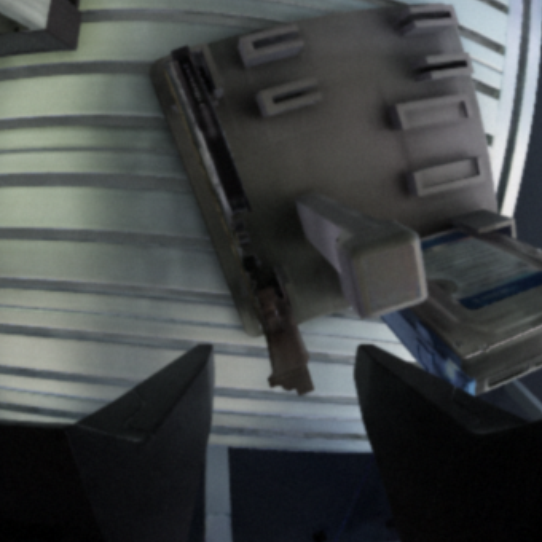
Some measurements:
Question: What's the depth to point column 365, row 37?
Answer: Around 24.7 cm.

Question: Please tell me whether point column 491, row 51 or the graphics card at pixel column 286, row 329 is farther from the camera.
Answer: Point column 491, row 51 is deeper.

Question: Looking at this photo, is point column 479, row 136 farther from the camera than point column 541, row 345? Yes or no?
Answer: Yes

